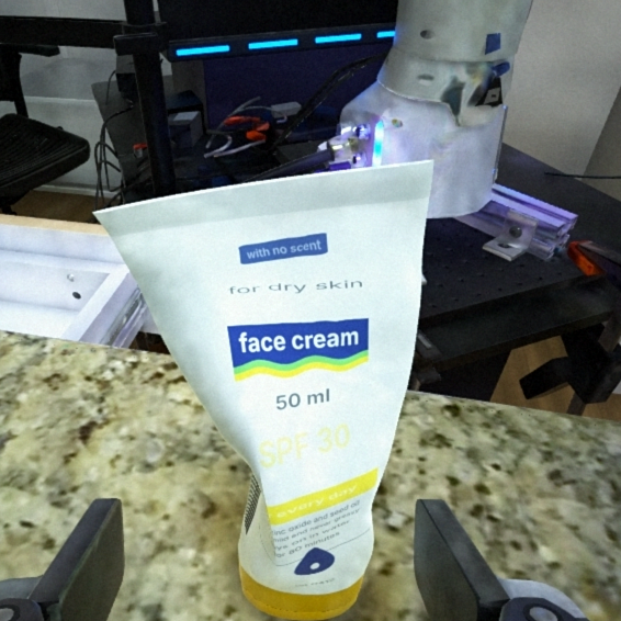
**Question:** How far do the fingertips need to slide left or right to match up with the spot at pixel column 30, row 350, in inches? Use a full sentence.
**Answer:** The side offset from the fingertips to the spot at pixel column 30, row 350 works out to 5.2 in left.

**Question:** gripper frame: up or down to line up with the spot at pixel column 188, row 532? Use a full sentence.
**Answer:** For pointing at the spot at pixel column 188, row 532, the required vertical shift in the tool frame is down.

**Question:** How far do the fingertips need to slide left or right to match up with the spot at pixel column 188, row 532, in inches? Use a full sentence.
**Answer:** The side offset from the fingertips to the spot at pixel column 188, row 532 works out to 1.2 in left.

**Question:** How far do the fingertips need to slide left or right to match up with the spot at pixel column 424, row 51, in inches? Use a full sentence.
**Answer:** The side offset from the fingertips to the spot at pixel column 424, row 51 works out to 5.4 in right.

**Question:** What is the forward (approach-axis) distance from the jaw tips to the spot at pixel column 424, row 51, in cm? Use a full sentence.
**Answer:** Depth-wise, along the approach, the spot at pixel column 424, row 51 lies in front of the fingers by 33.5 cm.

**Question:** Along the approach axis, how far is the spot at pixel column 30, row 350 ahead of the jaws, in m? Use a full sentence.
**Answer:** Ignoring sideways offset, the spot at pixel column 30, row 350 is ahead of the fingertips along the tool axis by 0.154 m.

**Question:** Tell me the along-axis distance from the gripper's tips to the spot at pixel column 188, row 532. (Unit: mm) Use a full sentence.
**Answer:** The approach depth from the fingertips to the spot at pixel column 188, row 532 is about 63 mm.

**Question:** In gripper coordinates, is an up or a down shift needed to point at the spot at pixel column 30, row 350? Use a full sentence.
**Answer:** To aim directly at the spot at pixel column 30, row 350, the end effector must shift, in its own frame, up.

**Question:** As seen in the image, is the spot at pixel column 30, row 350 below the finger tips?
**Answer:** No.

